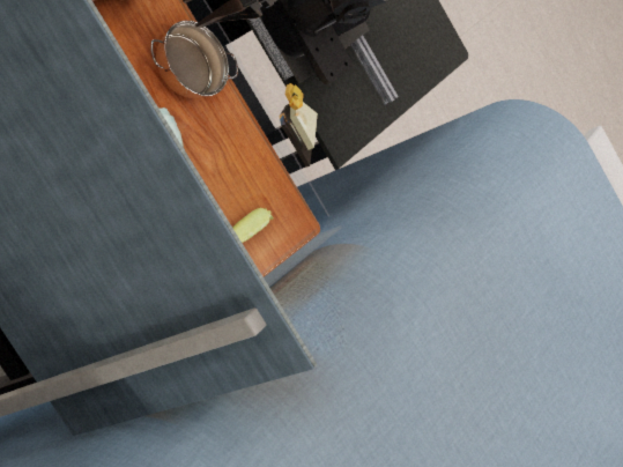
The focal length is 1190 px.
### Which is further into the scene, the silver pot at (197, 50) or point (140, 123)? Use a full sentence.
Comparing point (140, 123) and the silver pot at (197, 50), the more distant object is the silver pot at (197, 50).

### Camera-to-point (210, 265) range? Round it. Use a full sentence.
From the lens, point (210, 265) is about 111 centimetres away.

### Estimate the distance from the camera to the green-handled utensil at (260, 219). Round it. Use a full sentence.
The estimated depth of the green-handled utensil at (260, 219) from the camera is 151 centimetres.

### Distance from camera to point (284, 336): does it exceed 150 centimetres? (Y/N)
N

